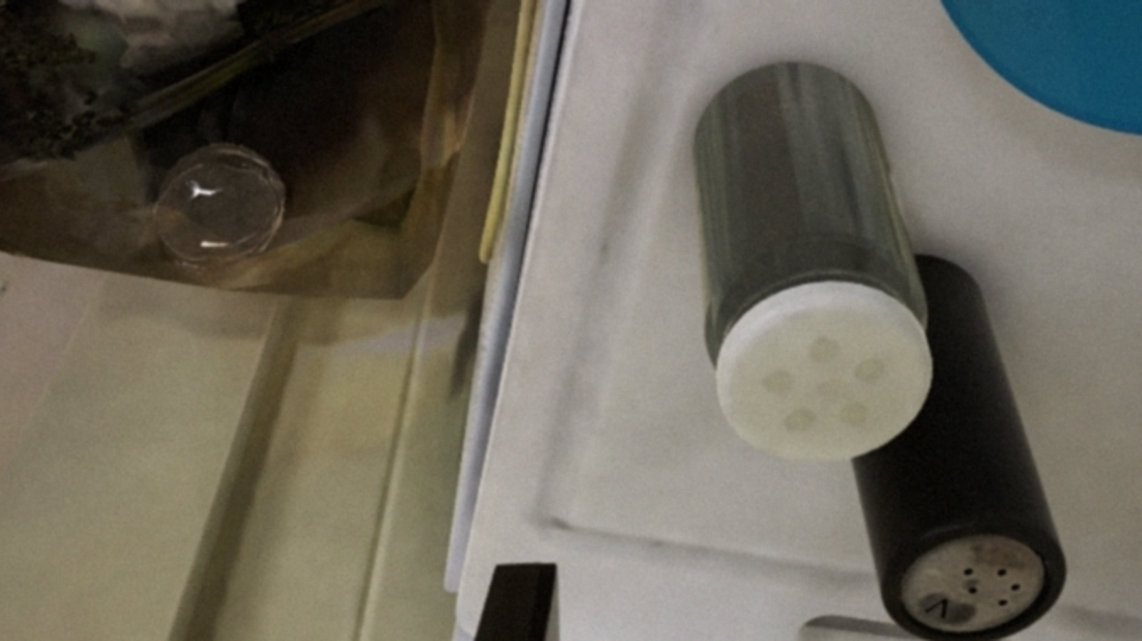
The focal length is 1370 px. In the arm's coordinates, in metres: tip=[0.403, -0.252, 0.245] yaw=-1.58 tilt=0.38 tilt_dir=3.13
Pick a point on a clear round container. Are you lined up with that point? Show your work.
Clear round container: pixel (198, 224)
Going straight down, the gripper lands at: (790, 15)
Error right in the image ≈ -0.187 m
Error up in the image ≈ -0.132 m
Image right, in the arm's axes = (cos(yaw), sin(yaw)) = (cos(-1.58), sin(-1.58)) = (-0.009, -1.000)
Image up, in the arm's axes = (-sin(yaw), cos(yaw)) = (1.000, -0.009)
Move = error right × image right + error up × image up = -0.187 × (-0.009, -1.000) + (-0.132) × (1.000, -0.009) = (-0.130, 0.188) m
Target = tip + move = (0.403, -0.252) + (-0.130, 0.188) = (0.273, -0.064) m
Distance to move = √((-0.130)² + 0.188²) = 0.229 m
Lined up (within 0.02 m)? 0.229 ≥ 0.02, so no
